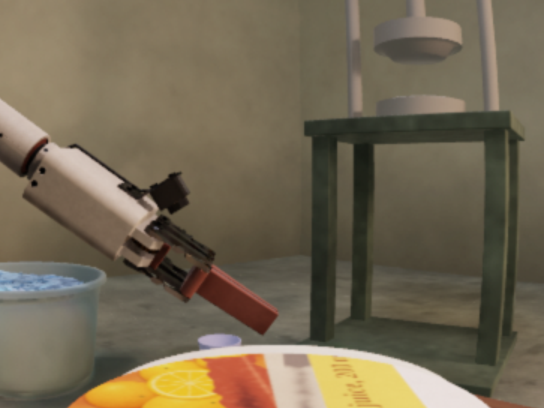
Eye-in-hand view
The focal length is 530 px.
camera to the large round bucket at 53,339 distance pls
Measure in cm. about 91.6 cm
Which is at a greater distance from the camera, point 84,224 or point 24,294? point 24,294
camera to point 83,198 distance pls
Measure in cm. about 34.3 cm
Camera-wise, point 149,230 or point 274,390, which is closer? point 274,390
Is point 48,345 nearer to the point the photo was taken from than point 222,384? Answer yes or no. no
What's the straight distance from the large round bucket at 53,339 over to point 222,384, in cm? about 77.0 cm
